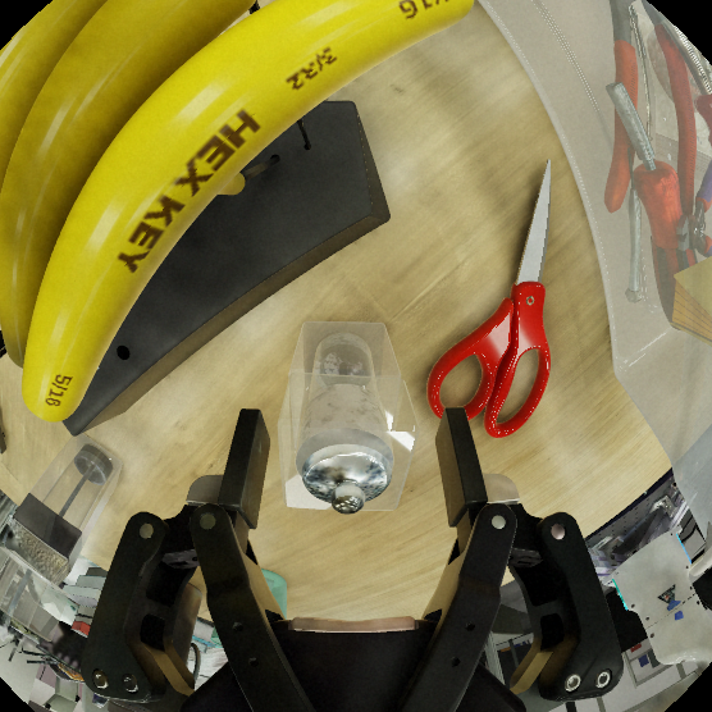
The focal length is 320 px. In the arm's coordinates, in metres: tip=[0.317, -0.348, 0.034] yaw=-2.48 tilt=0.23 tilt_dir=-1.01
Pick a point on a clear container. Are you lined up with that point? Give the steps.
Clear container: pixel (354, 354)
Where the gripper would land: (350, 365)
Offset right in the picture ≈ 0.001 m
Offset up in the picture ≈ 0.019 m
Picture right, in the arm's axes = (cos(yaw), sin(yaw)) = (cos(-2.48), sin(-2.48)) = (-0.789, -0.614)
Picture up, in the arm's axes = (-sin(yaw), cos(yaw)) = (0.614, -0.789)
Move = offset right × picture right + offset up × picture up = 0.001 × (-0.789, -0.614) + 0.019 × (0.614, -0.789) = (0.011, -0.016) m
Target = tip + move = (0.317, -0.348) + (0.011, -0.016) = (0.328, -0.364) m
Distance to move = √(0.011² + (-0.016)²) = 0.019 m
Lined up (within 0.02 m)? 0.019 < 0.02, so yes
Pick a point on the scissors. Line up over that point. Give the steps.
Scissors: pixel (519, 315)
Where the gripper would land: (350, 365)
Offset right in the picture ≈ 0.083 m
Offset up in the picture ≈ 0.027 m
Picture right, in the arm's axes = (cos(yaw), sin(yaw)) = (cos(-2.48), sin(-2.48)) = (-0.789, -0.614)
Picture up, in the arm's axes = (-sin(yaw), cos(yaw)) = (0.614, -0.789)
Move = offset right × picture right + offset up × picture up = 0.083 × (-0.789, -0.614) + 0.027 × (0.614, -0.789) = (-0.049, -0.072) m
Target = tip + move = (0.317, -0.348) + (-0.049, -0.072) = (0.268, -0.420) m
Distance to move = √((-0.049)² + (-0.072)²) = 0.087 m
Lined up already (within 0.02 m)? 0.087 ≥ 0.02, so no
